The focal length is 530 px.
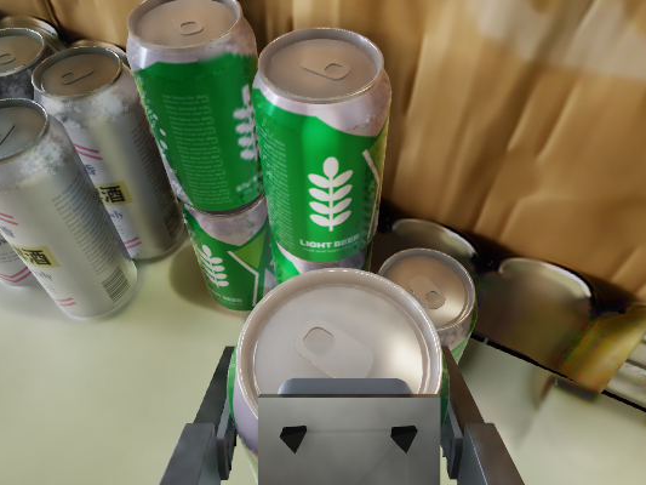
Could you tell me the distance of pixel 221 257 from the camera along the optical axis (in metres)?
0.35

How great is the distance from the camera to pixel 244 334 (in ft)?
0.47

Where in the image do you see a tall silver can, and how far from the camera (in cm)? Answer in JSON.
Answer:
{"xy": [4, 153], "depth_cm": 28.6}

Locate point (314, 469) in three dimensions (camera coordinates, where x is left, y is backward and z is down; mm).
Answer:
(1, -78, 34)

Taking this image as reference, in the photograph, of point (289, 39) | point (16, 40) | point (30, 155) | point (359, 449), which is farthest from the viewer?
point (16, 40)

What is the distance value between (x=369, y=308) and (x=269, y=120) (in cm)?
10.8

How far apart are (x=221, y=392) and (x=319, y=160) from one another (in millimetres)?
114

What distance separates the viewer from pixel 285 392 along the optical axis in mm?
87

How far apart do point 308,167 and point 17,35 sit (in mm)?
260

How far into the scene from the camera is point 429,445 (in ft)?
0.26

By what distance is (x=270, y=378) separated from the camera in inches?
5.41

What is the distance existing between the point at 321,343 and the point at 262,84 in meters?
0.13

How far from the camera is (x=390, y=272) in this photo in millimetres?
297

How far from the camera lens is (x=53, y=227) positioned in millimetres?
321

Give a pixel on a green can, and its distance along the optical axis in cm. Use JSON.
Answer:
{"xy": [327, 74], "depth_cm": 22.3}

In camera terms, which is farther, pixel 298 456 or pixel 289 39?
pixel 289 39

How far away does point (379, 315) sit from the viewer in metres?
0.15

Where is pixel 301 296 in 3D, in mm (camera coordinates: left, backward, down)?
(6, -153, 16)

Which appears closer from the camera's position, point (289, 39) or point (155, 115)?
point (289, 39)
